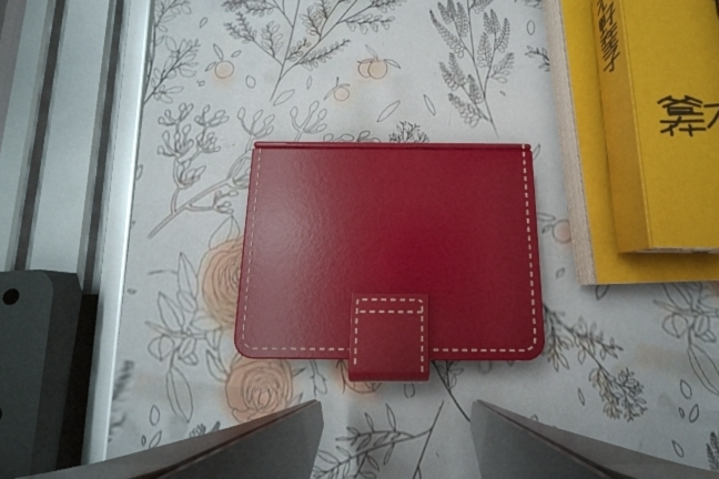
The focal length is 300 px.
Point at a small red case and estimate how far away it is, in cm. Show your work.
Location: (391, 235)
Endpoints: (241, 261), (539, 263)
Apparent size = sqrt((539 - 241)^2 + (263 - 261)^2) = 298 px
Real size: about 10.5 cm
Distance = focal length * real size / apparent size = 300 * 10.5 / 298 = 10.6 cm
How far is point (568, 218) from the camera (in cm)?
12.4
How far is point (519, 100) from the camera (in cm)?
13.3
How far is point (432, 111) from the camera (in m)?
0.132
